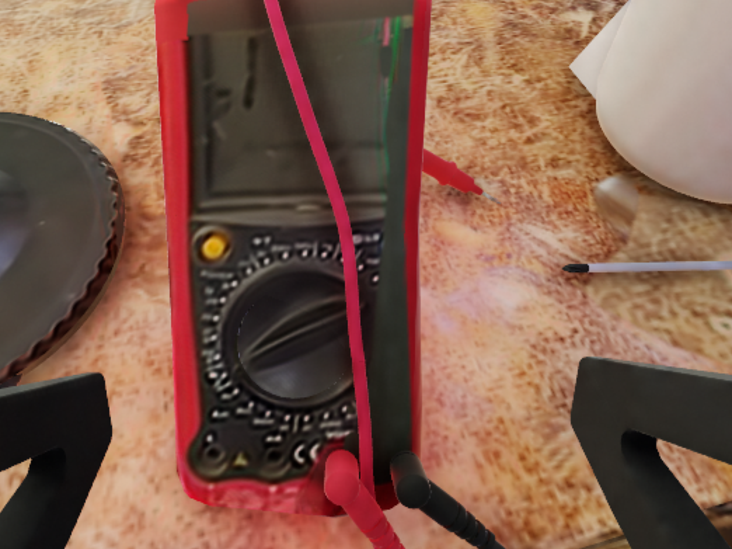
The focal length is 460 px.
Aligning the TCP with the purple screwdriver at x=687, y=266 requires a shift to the right.
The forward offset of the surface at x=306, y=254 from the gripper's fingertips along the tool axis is 51 millimeters.
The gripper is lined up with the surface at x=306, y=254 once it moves 9 millimeters to the left and 15 millimeters up.
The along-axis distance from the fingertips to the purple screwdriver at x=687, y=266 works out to 118 millimeters.
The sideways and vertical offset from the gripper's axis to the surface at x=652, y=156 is 153 millimeters to the right and 39 millimeters up.
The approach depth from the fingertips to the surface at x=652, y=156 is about 150 millimeters.
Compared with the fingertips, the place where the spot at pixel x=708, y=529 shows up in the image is lower.
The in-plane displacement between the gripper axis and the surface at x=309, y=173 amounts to 8 millimeters to the left and 37 millimeters up.
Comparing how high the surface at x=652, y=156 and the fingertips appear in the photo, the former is higher.
